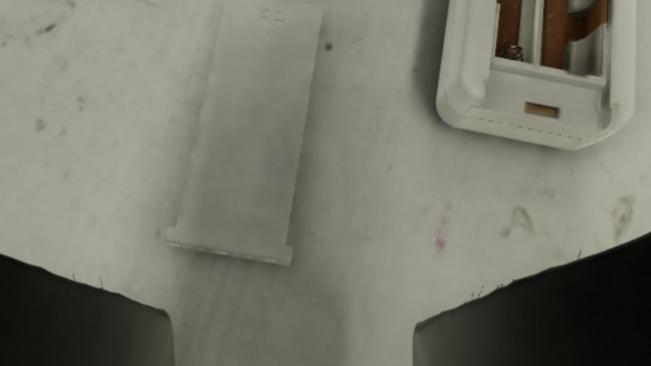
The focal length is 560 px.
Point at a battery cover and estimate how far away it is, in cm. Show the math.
Pixel: (226, 151)
Edges: (199, 116), (303, 133)
Apparent size = √((303 − 199)² + (133 − 116)²) = 105 px
Physical size ≈ 2.4 cm
Depth = focal length × physical size / apparent size = 560 × 2.4 / 105 = 12.8 cm
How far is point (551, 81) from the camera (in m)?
0.115
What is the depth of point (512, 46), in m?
0.119
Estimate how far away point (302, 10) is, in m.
0.136
